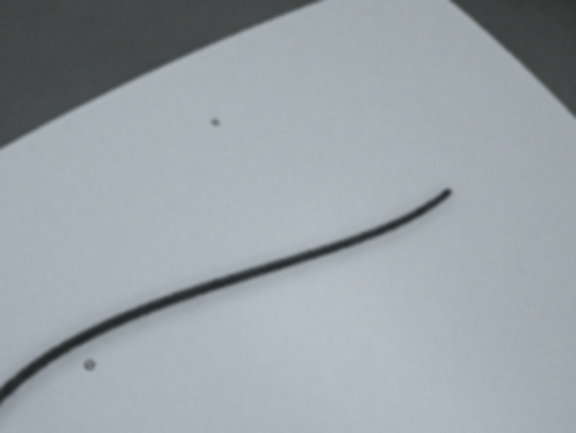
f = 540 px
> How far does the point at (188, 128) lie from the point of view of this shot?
12.7 inches
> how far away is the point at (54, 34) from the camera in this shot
51.1 inches
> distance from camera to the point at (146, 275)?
10.4 inches
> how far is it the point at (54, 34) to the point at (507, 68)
47.4 inches
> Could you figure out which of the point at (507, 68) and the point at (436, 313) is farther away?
the point at (507, 68)
